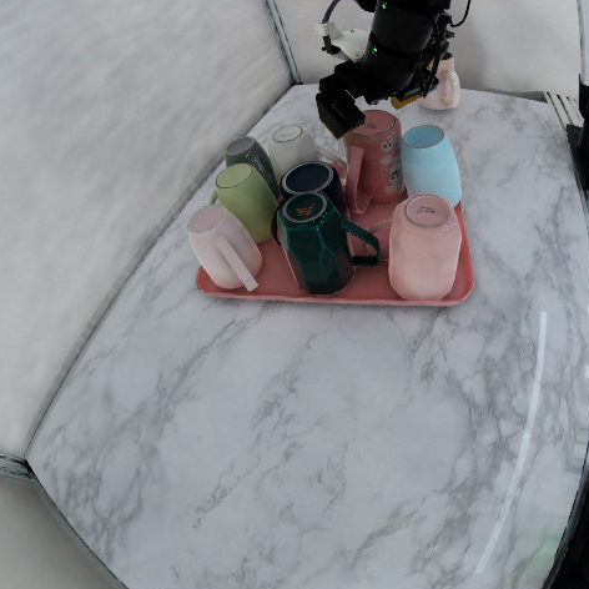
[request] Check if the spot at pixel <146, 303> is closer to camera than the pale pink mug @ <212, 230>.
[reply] No
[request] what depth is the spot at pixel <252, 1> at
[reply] In this image, the depth of the spot at pixel <252, 1> is roughly 59 cm.
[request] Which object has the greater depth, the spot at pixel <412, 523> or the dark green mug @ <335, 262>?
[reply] Of the spot at pixel <412, 523> and the dark green mug @ <335, 262>, the one sitting further away is the dark green mug @ <335, 262>.
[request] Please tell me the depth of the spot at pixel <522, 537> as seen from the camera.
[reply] Along the camera's viewing axis, the spot at pixel <522, 537> is 20 cm out.
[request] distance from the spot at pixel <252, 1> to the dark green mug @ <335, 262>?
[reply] From the spot at pixel <252, 1> to the dark green mug @ <335, 262> it is 78 cm.
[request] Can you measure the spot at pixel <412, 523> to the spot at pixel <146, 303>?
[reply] The real-world distance between the spot at pixel <412, 523> and the spot at pixel <146, 303> is approximately 47 cm.
